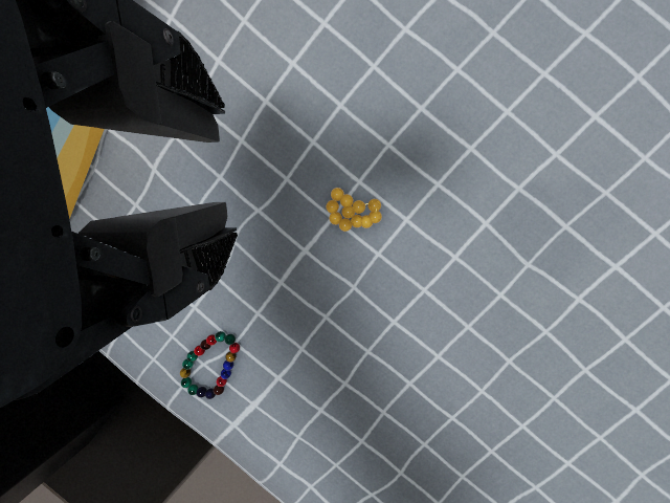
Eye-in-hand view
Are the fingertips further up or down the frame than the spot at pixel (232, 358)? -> up
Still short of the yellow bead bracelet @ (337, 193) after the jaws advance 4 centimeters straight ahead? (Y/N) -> Y
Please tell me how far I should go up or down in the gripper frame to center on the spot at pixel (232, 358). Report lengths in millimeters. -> 171 millimeters down
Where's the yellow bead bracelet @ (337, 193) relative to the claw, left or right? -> right
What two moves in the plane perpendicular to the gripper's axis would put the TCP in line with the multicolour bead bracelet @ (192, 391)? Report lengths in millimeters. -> 79 millimeters to the left / 206 millimeters down
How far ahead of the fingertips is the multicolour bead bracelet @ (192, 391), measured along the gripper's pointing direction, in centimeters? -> 6.9 centimeters
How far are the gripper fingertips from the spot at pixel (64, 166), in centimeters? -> 18.6 centimeters
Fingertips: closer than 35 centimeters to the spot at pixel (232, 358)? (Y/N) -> Y
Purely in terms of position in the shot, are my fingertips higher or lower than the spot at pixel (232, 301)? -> higher
